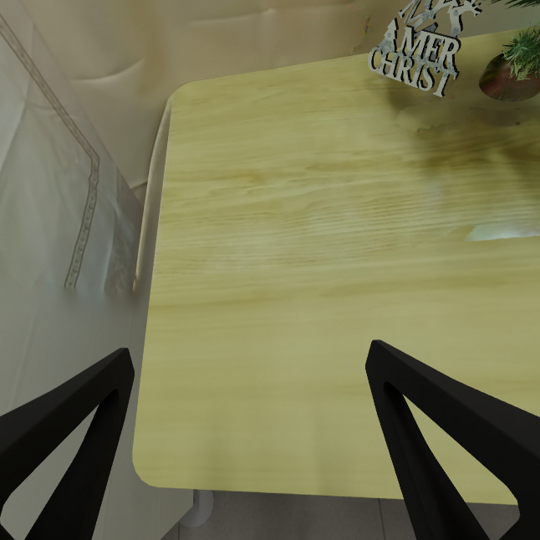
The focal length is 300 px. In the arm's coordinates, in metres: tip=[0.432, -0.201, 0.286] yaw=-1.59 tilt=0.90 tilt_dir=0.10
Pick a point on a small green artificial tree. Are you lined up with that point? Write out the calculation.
Small green artificial tree: pixel (539, 52)
Where the gripper would land if lowered straight down: (276, 387)
Offset right in the image ≈ 0.250 m
Offset up in the image ≈ 0.278 m
Image right, in the arm's axes = (cos(yaw), sin(yaw)) = (cos(-1.59), sin(-1.59)) = (-0.019, -1.000)
Image up, in the arm's axes = (-sin(yaw), cos(yaw)) = (1.000, -0.019)
Move = offset right · image right + offset up · image up = 0.250 · (-0.019, -1.000) + 0.278 · (1.000, -0.019) = (0.273, -0.255) m
Target = tip + move = (0.432, -0.201) + (0.273, -0.255) = (0.705, -0.456) m
Distance to move = √(0.273² + (-0.255)²) = 0.374 m
Lined up (within 0.02 m)? 0.374 ≥ 0.02, so no
